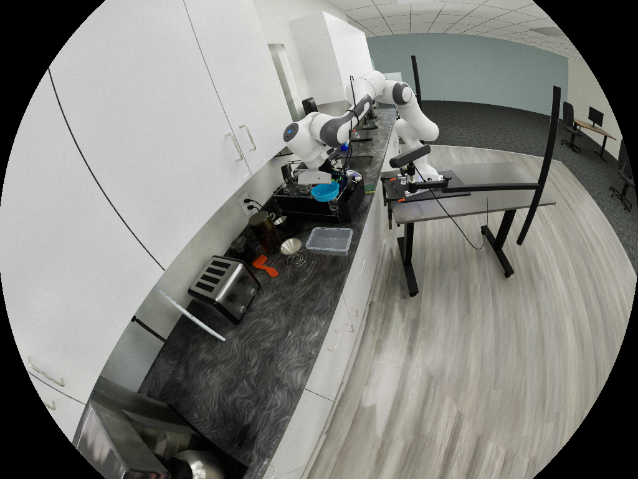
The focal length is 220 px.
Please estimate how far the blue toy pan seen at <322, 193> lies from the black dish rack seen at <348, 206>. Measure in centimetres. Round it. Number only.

18

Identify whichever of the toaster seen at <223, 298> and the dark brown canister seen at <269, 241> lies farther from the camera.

dark brown canister

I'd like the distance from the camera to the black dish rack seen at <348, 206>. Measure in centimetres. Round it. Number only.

105

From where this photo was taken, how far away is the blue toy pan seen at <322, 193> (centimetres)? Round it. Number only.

93

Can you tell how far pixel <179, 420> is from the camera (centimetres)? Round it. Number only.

50

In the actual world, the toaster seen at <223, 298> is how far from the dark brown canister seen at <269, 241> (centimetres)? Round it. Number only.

39

